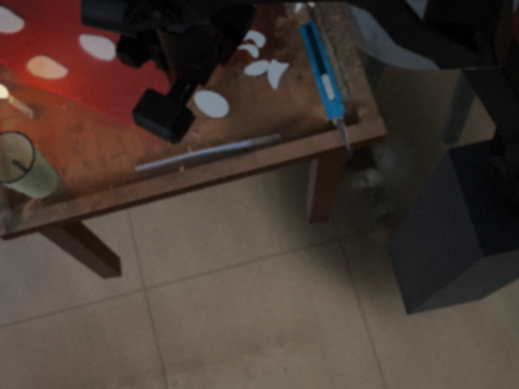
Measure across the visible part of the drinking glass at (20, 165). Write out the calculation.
Physical size ≈ 5.8 cm
Edge pixels: (2, 184), (37, 149)
Size in the image = √((37 - 2)² + (184 - 149)²) = 49 px
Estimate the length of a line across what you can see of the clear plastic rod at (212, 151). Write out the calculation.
Physical size ≈ 19.2 cm
Edge pixels: (134, 169), (280, 136)
Size in the image = √((280 - 134)² + (169 - 136)²) = 150 px
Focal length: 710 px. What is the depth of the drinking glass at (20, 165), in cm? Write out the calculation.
Depth = focal length × physical size / size in the image = 710 × 5.8 / 49 = 84.0 cm
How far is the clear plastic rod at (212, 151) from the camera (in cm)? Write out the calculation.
Depth = focal length × physical size / size in the image = 710 × 19.2 / 150 = 90.9 cm
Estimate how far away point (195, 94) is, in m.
0.948
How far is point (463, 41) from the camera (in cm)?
53.3
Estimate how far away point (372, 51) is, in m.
1.072
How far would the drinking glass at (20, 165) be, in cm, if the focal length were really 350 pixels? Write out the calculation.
Depth = focal length × physical size / size in the image = 350 × 5.8 / 49 = 41.4 cm
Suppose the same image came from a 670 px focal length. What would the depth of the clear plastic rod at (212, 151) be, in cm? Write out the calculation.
Depth = focal length × physical size / size in the image = 670 × 19.2 / 150 = 85.8 cm
